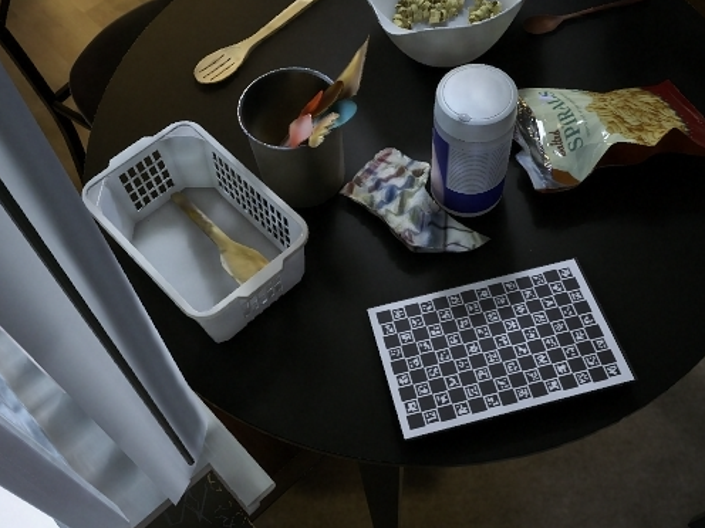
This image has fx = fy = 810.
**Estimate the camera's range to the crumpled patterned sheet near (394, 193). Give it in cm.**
About 119.4 cm.

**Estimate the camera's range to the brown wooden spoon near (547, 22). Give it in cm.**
About 136.5 cm.

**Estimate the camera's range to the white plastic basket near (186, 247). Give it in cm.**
About 118.5 cm.

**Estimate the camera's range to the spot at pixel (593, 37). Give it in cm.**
About 134.8 cm.

